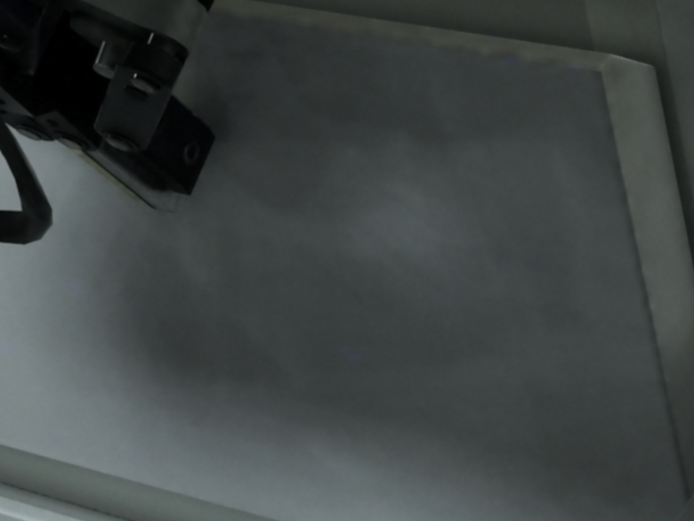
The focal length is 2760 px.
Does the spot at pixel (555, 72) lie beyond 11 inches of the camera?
yes
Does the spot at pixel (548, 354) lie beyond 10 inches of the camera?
yes
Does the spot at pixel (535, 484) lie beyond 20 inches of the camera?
yes
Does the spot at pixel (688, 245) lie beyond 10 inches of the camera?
yes
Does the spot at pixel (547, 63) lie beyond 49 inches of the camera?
no
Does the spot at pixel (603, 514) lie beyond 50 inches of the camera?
no
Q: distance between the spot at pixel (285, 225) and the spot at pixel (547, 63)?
4.0 inches
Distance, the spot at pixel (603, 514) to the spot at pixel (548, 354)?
1.8 inches
